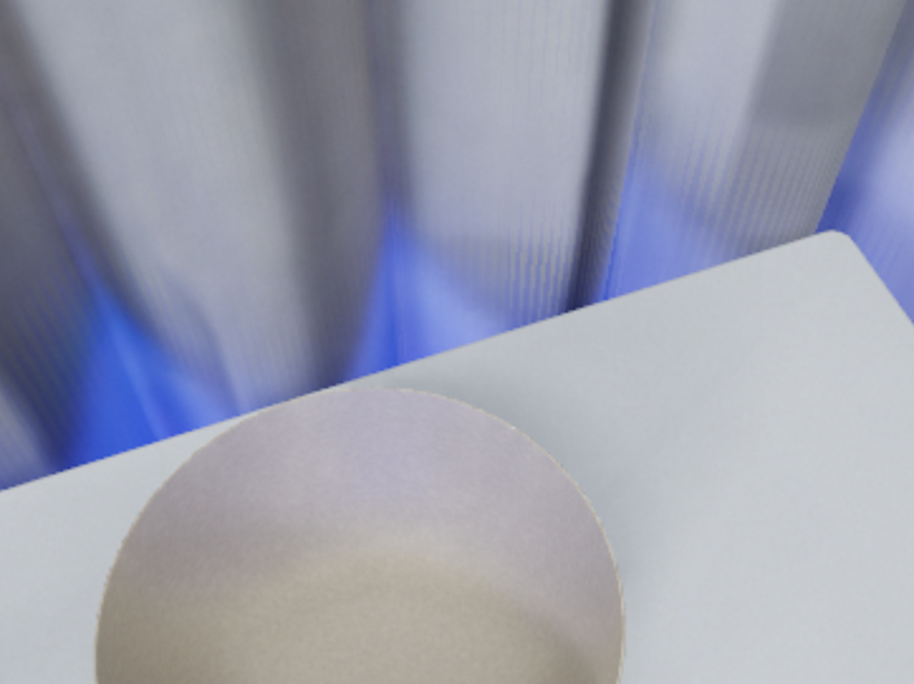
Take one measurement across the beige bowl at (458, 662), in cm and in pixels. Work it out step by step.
Real size: about 15.0 cm
Opposite edges: (93, 644), (626, 644)
Apparent size = 626 - 93 = 533 px
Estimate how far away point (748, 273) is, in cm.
52.5
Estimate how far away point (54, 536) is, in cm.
44.5
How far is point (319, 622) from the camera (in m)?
0.388
